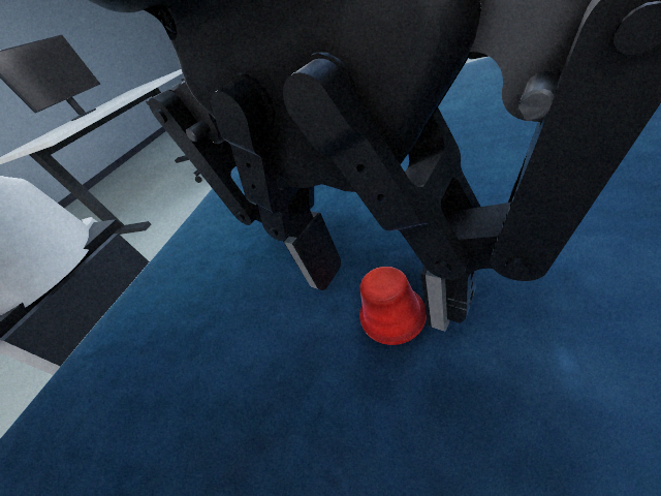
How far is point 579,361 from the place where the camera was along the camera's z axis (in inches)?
4.26

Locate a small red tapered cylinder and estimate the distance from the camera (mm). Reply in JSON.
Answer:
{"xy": [397, 302], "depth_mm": 122}

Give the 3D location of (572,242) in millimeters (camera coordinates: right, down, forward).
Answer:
(123, -3, 144)

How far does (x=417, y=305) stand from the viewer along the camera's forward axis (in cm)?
13.6

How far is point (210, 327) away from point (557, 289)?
191 millimetres

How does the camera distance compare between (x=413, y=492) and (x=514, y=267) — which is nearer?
(x=514, y=267)

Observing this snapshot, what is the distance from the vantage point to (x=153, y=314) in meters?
0.209

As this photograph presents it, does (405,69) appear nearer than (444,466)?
Yes

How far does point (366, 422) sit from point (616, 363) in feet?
0.315

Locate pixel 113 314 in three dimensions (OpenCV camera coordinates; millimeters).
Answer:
(-173, 53, 225)

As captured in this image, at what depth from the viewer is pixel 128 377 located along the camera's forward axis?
0.570 feet

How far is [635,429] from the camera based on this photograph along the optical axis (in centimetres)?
9.1

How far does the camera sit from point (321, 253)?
0.143 meters

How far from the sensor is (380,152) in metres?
0.062

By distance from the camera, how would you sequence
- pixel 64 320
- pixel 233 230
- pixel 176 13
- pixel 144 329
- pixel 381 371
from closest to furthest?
1. pixel 176 13
2. pixel 381 371
3. pixel 144 329
4. pixel 233 230
5. pixel 64 320

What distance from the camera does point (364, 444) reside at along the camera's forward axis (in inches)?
4.37

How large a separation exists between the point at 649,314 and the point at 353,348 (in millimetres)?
120

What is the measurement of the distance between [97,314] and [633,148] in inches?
19.45
